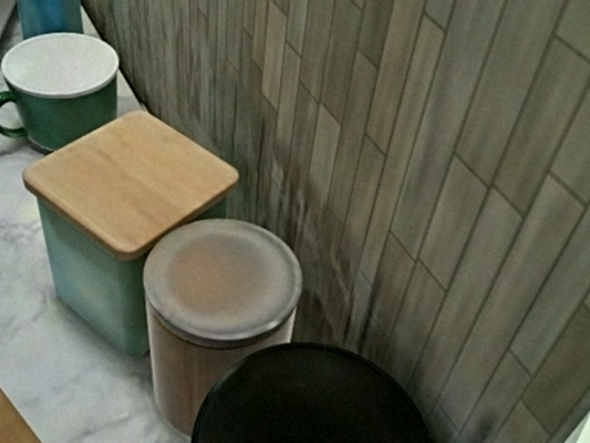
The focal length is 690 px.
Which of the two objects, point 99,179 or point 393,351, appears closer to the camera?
point 393,351

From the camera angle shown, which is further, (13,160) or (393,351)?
(13,160)

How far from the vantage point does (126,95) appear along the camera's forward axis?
32.37 inches

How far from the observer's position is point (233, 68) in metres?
0.543

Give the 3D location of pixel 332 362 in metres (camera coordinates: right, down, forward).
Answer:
(0.024, 0.090, 0.441)

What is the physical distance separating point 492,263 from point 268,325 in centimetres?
17.0

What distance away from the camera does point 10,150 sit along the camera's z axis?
73.7cm

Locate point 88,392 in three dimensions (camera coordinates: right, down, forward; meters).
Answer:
(-0.163, 0.135, 0.551)

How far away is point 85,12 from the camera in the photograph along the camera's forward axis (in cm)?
94.3

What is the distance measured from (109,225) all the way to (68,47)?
32.8 cm

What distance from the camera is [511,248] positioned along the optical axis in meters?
0.307

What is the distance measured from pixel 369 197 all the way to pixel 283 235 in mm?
148

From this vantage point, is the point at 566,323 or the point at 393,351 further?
the point at 393,351

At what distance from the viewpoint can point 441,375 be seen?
391 millimetres

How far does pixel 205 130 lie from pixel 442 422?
14.10 inches

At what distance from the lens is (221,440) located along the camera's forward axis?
0.480m

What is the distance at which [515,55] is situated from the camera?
274 mm
